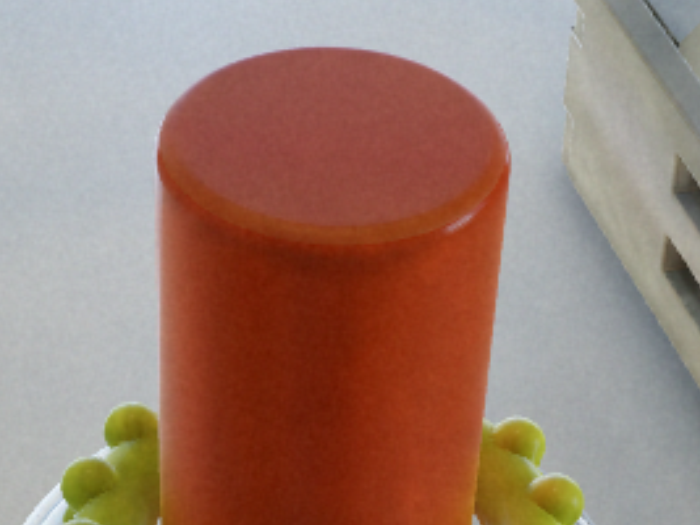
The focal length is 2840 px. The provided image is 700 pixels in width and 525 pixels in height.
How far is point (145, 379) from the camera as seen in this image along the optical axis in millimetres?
589

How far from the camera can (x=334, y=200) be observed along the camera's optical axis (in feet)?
1.018

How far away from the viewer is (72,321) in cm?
60.3

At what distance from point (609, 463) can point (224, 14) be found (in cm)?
18.4

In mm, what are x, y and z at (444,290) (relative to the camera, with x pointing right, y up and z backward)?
(10, -3, -314)

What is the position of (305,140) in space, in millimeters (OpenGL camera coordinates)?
(-5, 14, -319)

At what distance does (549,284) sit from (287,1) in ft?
0.417

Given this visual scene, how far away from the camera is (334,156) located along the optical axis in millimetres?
317

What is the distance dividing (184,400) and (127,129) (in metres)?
0.336

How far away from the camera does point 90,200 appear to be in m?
0.638

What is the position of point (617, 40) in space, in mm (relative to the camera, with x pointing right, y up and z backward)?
(57, 48, -609)

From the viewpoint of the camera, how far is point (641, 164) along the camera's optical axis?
60.6 cm

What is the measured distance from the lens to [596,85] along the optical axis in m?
0.625

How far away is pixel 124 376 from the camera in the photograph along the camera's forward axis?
1.933 feet

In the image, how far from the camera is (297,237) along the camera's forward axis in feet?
1.003

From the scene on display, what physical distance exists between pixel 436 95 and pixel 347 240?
29 millimetres
